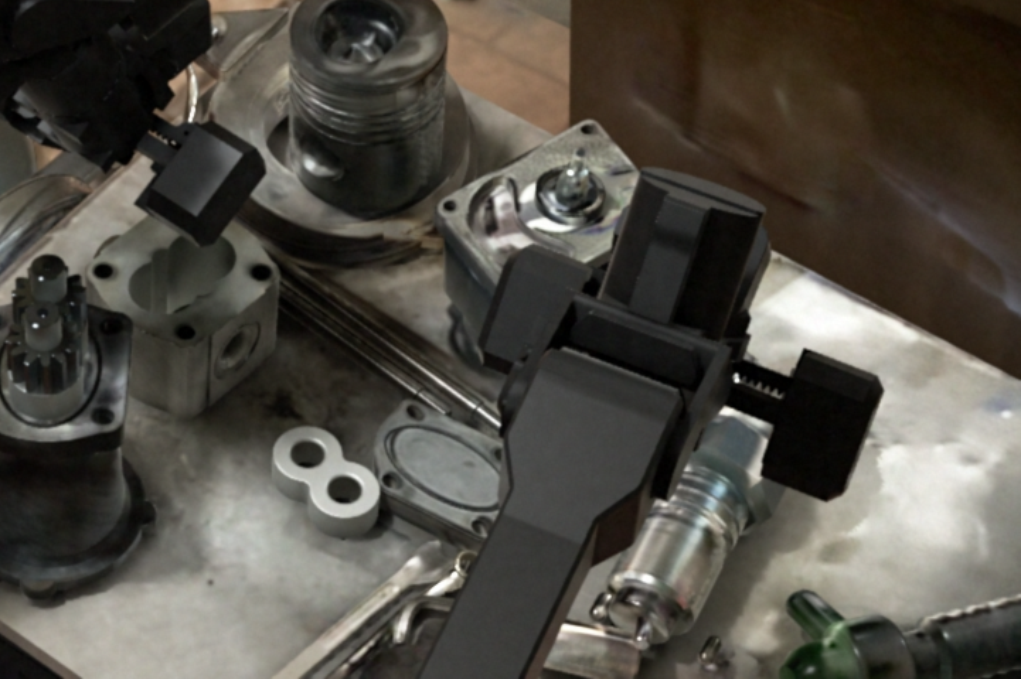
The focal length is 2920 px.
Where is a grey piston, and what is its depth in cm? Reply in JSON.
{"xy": [353, 38], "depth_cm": 179.9}
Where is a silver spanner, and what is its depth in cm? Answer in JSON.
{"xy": [425, 565], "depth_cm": 170.1}
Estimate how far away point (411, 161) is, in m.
1.807
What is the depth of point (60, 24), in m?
1.501
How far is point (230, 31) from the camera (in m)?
1.914
